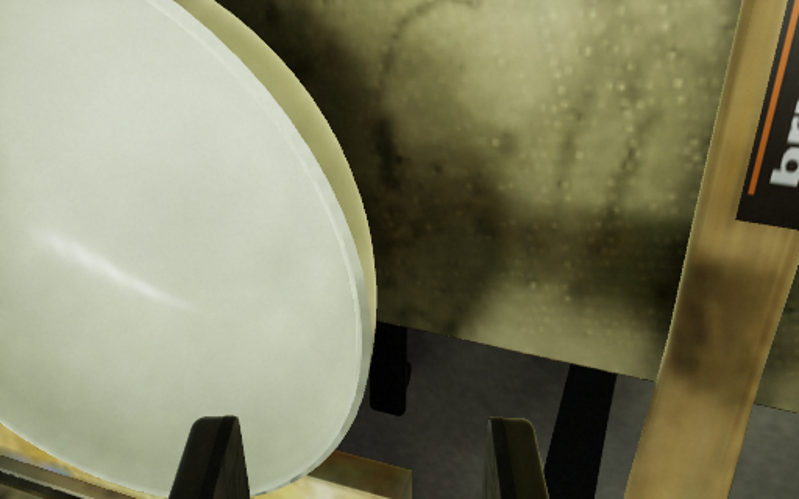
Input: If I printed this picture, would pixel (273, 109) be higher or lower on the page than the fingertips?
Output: higher
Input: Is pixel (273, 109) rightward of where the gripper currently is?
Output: no
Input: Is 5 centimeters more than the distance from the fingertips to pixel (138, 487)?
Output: no
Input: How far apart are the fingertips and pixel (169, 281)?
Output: approx. 121 millimeters
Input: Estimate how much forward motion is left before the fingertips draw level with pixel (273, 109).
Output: approx. 38 millimeters
